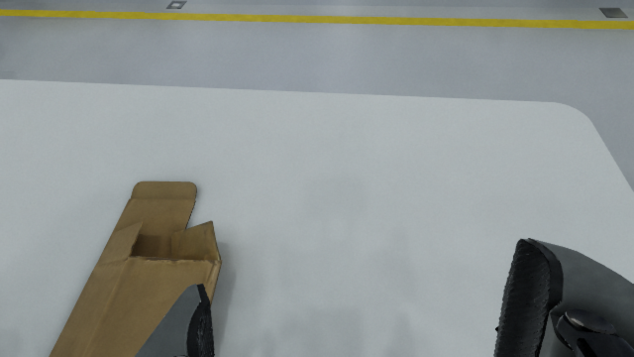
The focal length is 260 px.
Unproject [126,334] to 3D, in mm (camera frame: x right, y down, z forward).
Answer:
(-138, 113, 190)

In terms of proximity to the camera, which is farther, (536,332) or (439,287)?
(439,287)

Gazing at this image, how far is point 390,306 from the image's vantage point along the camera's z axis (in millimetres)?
231

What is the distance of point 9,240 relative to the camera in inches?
11.33

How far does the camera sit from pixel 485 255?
25.1 centimetres

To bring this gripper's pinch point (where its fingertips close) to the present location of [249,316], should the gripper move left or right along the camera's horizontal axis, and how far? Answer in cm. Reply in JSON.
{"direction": "left", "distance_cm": 7.1}

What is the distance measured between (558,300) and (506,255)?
0.722 feet

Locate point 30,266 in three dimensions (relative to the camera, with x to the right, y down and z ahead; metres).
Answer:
(-0.294, 0.090, 0.270)

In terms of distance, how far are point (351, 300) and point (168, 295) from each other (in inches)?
5.89

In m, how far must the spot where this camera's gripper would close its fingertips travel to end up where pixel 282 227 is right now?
0.17

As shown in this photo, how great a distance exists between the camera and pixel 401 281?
24.2 centimetres

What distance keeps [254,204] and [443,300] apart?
207mm

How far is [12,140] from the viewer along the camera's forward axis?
37.4 cm

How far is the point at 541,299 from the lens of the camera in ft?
0.25

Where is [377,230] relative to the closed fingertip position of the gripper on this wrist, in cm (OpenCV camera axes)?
(5.1, 0.9, 15.4)

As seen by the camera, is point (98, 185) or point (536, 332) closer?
point (536, 332)

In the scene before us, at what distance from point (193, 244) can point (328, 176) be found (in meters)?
0.16

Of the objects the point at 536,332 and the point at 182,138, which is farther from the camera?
the point at 182,138

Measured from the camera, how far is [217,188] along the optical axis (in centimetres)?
31.0

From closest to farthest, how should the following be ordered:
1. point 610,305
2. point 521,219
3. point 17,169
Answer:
point 610,305 < point 521,219 < point 17,169

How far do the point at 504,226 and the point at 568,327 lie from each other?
24.6cm

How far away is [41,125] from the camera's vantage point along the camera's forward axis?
38.8 centimetres

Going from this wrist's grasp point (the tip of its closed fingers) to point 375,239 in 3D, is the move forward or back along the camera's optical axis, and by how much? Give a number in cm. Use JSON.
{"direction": "forward", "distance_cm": 14.9}

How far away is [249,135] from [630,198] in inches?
16.98

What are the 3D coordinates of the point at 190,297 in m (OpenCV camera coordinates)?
(-0.041, 0.039, 0.085)

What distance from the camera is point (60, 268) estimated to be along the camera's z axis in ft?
0.88

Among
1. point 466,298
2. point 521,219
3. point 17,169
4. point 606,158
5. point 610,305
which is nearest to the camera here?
point 610,305
